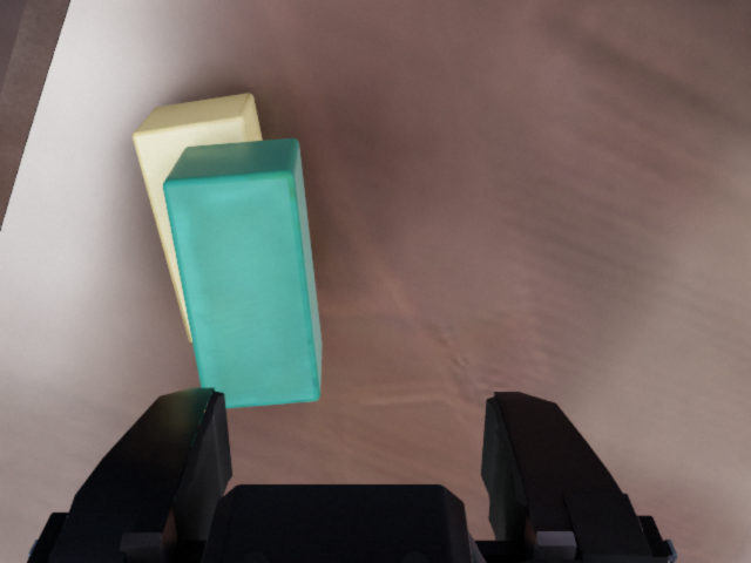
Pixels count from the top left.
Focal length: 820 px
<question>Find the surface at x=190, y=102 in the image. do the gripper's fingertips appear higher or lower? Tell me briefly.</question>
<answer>The gripper's fingertips are lower in the image.</answer>
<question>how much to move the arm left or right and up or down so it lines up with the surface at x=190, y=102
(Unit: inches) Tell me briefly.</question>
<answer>2 inches left and 2 inches up, roughly.</answer>
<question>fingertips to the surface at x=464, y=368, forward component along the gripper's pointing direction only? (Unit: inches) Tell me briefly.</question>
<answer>4 inches.</answer>
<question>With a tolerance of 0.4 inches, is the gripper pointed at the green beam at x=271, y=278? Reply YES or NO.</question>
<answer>NO</answer>
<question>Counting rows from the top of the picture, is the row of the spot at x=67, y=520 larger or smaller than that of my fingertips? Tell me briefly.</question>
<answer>The row number is larger for the spot at x=67, y=520.</answer>
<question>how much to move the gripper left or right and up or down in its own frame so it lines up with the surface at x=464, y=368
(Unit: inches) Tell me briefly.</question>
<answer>You'd move 1 inch right and 2 inches down.</answer>
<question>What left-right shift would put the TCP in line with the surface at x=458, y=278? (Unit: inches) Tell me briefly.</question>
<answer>From here, 1 inch right.</answer>
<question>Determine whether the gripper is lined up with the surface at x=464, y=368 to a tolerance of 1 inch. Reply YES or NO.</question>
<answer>NO</answer>
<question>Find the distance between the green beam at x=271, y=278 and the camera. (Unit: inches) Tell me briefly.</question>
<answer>Looks like 7 inches.</answer>
